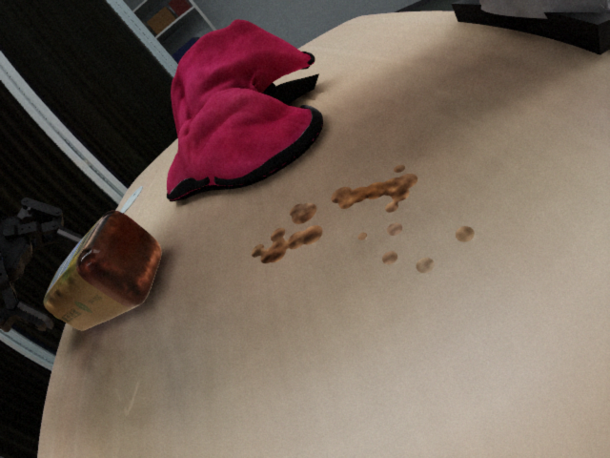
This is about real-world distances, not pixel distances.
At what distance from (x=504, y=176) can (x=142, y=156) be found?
0.881m

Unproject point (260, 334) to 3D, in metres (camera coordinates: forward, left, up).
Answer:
(0.107, 0.018, -0.043)

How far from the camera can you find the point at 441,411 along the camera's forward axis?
56mm

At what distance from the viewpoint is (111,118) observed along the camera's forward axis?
63.9 centimetres

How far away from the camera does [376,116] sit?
0.534 feet

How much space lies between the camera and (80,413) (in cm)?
14.1

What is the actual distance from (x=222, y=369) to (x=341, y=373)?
5.5 cm

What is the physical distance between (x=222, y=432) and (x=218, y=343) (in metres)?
0.042

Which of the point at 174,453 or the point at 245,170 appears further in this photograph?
the point at 245,170

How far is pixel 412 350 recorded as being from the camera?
7.2cm

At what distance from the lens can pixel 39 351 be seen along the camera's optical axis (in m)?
0.442

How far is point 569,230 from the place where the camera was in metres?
0.061

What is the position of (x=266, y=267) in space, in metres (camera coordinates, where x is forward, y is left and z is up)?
(0.131, 0.018, -0.018)

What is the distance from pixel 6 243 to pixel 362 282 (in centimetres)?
33.0

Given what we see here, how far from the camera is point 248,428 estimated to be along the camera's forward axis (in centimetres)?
8.1

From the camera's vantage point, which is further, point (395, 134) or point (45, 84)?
point (45, 84)

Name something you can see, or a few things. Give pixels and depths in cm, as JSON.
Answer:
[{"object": "plastic bottle", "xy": [124, 263], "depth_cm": 16.2}, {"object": "brown mess", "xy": [406, 181], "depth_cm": 11.5}]

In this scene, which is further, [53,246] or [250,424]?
[53,246]
